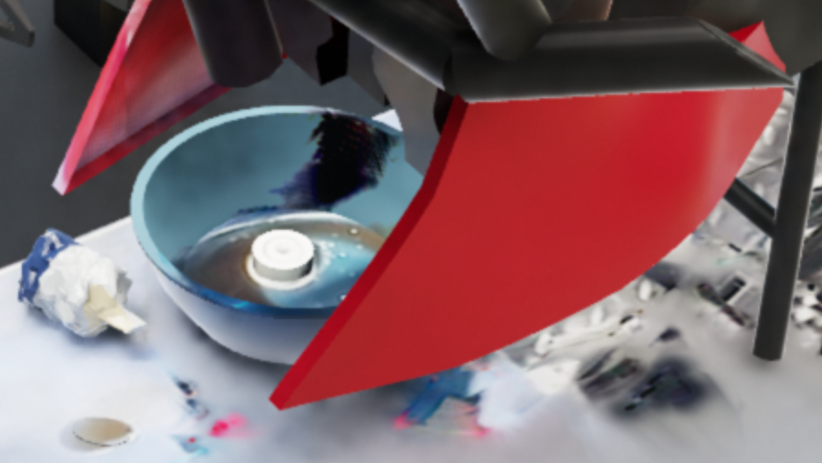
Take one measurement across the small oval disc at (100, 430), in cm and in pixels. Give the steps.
Physical span ≈ 3.7 cm
Edge pixels: (73, 426), (129, 436)
Span in the image = sqrt((129 - 73)^2 + (436 - 426)^2) = 57 px
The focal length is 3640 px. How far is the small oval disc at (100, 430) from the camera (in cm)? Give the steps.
Depth = focal length * physical span / span in the image = 3640 * 3.7 / 57 = 236.3 cm
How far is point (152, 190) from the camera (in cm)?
246.8
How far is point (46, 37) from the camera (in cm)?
335.5
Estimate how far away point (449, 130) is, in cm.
204.3
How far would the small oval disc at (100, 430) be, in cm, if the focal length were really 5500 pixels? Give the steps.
Depth = focal length * physical span / span in the image = 5500 * 3.7 / 57 = 357.0 cm
